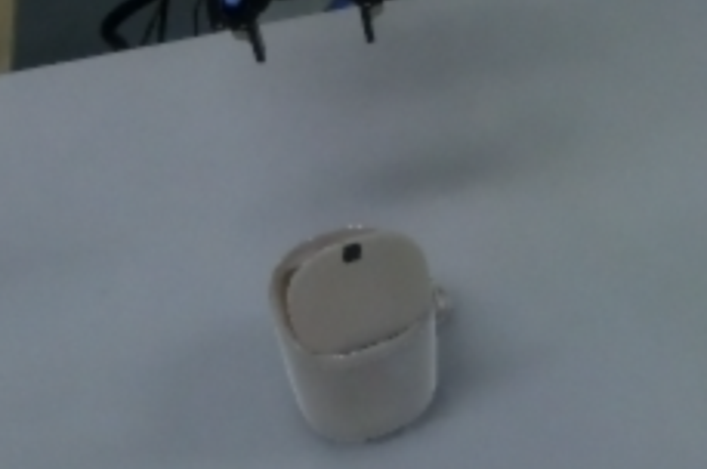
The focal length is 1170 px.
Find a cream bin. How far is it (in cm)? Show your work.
Position in the image: (381, 328)
Edges: (334, 231), (385, 434)
Span in the image = √((385 − 334)² + (434 − 231)²) = 209 px
Physical span ≈ 18.1 cm
Depth = focal length × physical span ÷ span in the image = 1170 × 18.1 ÷ 209 = 101.3 cm
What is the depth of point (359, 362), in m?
0.933
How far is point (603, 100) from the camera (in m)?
1.304
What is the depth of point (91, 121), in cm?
134.7
